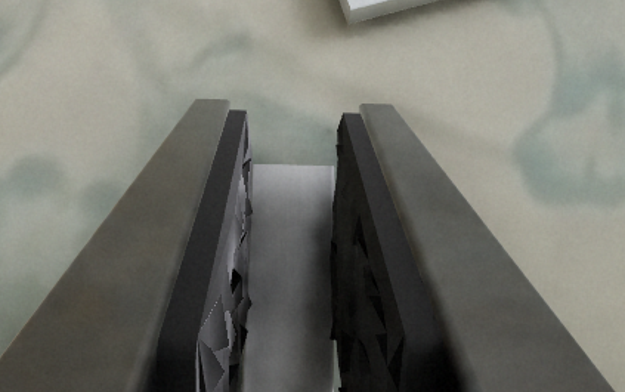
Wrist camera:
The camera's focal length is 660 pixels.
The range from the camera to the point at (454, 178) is 97 mm.
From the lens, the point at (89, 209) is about 94 mm away.
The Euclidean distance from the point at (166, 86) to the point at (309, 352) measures 45 mm.
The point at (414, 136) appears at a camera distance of 64 mm.
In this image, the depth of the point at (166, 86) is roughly 98 mm.
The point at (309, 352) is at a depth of 77 mm.
